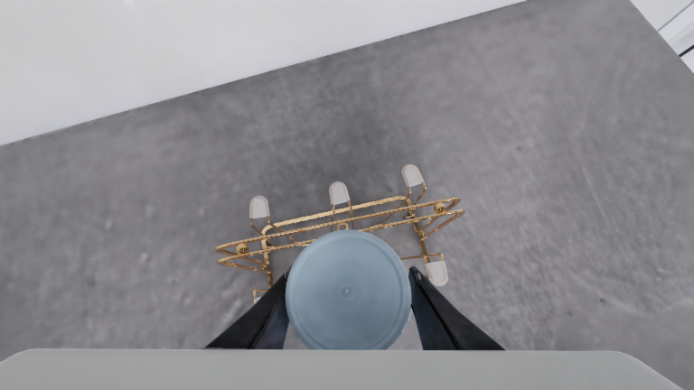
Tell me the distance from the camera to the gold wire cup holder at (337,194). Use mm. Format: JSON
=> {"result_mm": 284}
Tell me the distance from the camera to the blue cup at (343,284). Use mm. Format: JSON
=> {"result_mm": 126}
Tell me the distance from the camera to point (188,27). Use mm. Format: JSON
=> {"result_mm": 388}
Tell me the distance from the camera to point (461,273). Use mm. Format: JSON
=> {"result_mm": 397}
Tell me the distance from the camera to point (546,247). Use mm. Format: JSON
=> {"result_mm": 407}
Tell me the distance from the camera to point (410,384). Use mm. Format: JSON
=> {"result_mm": 21}
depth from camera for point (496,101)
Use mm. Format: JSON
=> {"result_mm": 481}
